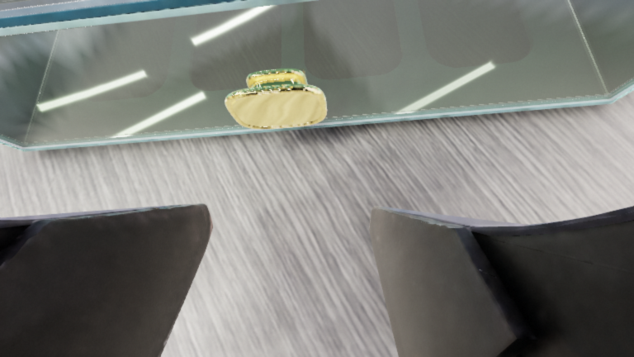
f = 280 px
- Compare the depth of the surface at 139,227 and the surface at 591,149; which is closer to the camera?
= surface at 139,227
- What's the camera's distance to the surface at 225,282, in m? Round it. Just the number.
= 0.14
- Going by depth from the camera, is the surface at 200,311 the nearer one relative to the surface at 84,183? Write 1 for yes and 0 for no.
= 1
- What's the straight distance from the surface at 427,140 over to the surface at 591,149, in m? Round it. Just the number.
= 0.08
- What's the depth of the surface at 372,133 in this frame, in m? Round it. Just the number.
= 0.15
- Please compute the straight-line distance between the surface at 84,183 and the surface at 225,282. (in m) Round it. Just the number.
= 0.11
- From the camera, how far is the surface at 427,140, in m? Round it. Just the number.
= 0.15
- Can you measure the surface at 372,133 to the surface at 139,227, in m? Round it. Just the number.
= 0.12
